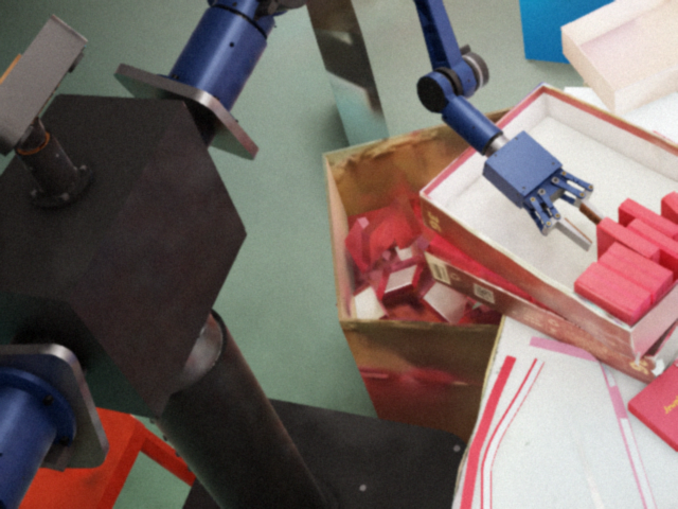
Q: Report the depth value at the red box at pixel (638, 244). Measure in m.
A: 1.27
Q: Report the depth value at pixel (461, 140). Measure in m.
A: 2.07
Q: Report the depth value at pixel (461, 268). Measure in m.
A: 1.46
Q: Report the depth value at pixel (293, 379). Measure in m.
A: 2.39
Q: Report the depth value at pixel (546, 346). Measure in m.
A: 1.42
